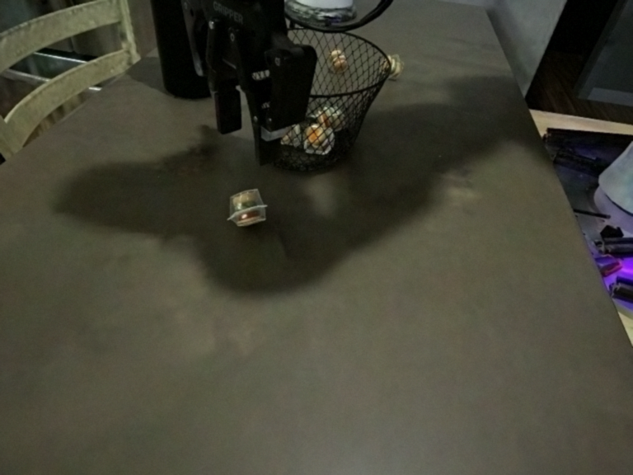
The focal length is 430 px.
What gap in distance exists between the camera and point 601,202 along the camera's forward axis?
63.9cm

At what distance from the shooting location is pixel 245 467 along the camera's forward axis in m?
0.268

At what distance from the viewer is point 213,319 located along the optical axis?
13.65 inches

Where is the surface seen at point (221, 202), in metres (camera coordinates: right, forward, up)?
(-0.102, 0.457, 0.037)

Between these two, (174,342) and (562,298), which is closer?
(174,342)

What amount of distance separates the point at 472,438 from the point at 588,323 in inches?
6.58

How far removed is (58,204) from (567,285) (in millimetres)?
507

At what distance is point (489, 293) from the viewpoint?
391mm

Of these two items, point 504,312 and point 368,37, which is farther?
point 368,37

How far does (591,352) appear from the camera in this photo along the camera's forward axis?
0.352 metres

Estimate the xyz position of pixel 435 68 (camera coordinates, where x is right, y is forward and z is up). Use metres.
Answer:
(0.220, 0.789, 0.311)

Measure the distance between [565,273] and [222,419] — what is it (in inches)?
13.58

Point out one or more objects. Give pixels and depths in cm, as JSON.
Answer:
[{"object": "burger", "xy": [253, 211], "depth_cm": 40.9}, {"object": "wooden chair", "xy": [27, 110], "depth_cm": 73.4}, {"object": "black basket", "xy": [339, 157], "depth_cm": 51.9}]

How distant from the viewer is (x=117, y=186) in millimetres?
462

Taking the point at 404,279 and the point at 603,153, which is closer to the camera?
the point at 404,279

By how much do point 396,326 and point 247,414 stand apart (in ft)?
0.454

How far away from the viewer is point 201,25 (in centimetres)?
34.4

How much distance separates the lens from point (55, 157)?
19.38 inches
